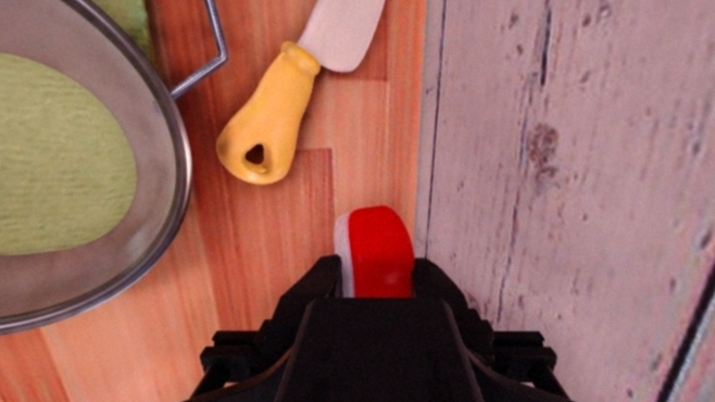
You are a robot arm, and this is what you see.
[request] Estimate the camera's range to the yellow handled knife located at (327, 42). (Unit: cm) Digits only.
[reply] 12.2
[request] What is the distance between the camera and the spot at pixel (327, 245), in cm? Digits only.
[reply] 15.5
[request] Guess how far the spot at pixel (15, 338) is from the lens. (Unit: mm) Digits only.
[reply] 118
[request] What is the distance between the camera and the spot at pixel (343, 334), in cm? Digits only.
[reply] 4.8
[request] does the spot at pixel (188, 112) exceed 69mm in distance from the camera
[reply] yes
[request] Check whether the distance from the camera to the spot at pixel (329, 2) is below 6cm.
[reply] no
